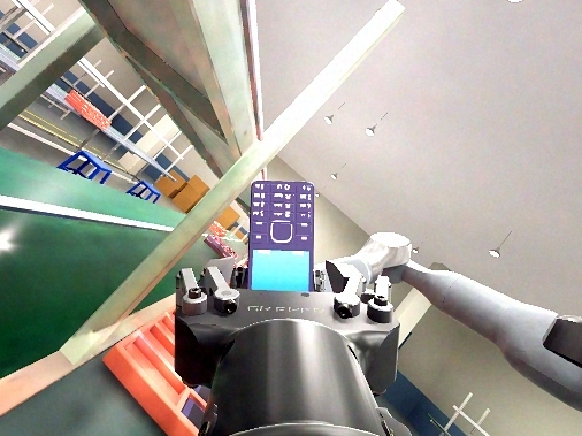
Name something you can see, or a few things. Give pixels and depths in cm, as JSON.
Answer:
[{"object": "pale green post", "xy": [96, 334], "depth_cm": 42.9}, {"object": "purple-blue phone", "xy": [274, 258], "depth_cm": 23.4}]

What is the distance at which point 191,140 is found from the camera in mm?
994

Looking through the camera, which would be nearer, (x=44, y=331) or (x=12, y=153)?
(x=44, y=331)

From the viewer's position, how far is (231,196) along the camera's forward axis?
472mm

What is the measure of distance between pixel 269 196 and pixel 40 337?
0.47 m

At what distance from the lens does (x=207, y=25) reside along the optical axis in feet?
0.64

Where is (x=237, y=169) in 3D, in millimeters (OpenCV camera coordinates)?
(-95, -85, 476)

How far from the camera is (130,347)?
53.0cm

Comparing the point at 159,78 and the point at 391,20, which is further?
the point at 391,20

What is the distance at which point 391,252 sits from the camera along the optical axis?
0.67 meters

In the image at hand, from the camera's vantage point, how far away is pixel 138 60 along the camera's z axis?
47.9 cm

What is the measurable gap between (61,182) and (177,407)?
917 mm

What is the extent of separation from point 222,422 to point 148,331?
2.196 ft

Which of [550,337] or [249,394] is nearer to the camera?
[249,394]

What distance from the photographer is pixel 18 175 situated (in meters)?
0.76

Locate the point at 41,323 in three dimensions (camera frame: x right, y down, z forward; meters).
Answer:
(-0.412, 0.174, 0.445)

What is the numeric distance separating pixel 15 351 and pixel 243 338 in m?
0.49

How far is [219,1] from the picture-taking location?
0.19 m
